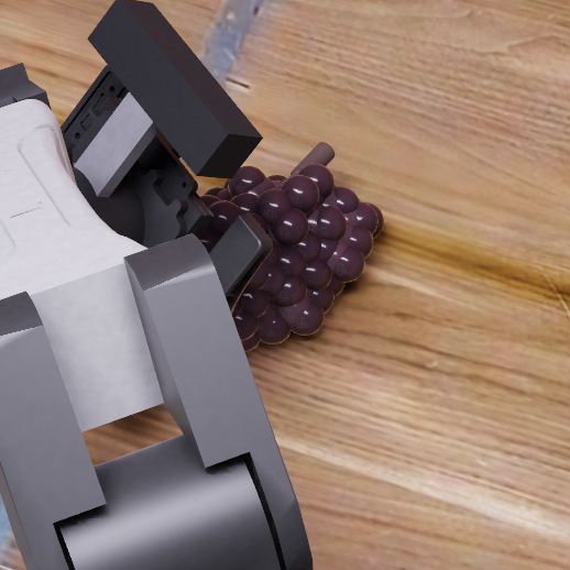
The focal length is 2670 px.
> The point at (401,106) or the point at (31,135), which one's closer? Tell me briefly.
The point at (31,135) is in front.
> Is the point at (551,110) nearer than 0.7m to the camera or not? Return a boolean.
False
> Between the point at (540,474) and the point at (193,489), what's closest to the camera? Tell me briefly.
The point at (193,489), by the look of it.
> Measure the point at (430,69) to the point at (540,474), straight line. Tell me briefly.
It's about 0.24m.
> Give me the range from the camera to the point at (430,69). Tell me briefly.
About 1.43m.
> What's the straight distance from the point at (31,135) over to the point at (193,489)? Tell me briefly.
About 0.20m apart.
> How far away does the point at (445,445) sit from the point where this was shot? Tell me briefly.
Somewhere near 1.32m.
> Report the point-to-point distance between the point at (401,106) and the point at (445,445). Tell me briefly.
0.20m or so.
